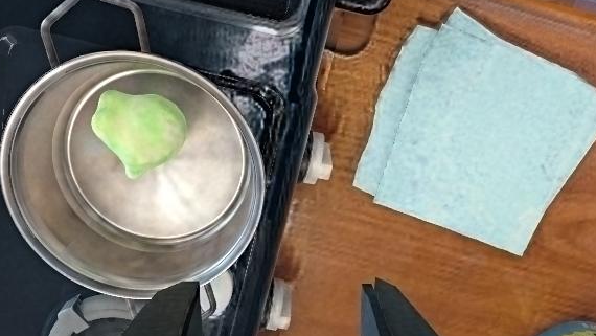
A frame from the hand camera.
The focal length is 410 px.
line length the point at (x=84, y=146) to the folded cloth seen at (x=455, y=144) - 0.192 m
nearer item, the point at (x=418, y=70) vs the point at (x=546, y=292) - The point at (x=418, y=70)
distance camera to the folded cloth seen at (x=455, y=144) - 0.235 m
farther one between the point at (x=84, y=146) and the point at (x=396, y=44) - The point at (x=396, y=44)
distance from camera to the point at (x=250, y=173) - 0.184 m
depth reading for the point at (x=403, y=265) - 0.267 m
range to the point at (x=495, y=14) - 0.215 m
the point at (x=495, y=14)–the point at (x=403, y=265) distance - 0.156 m
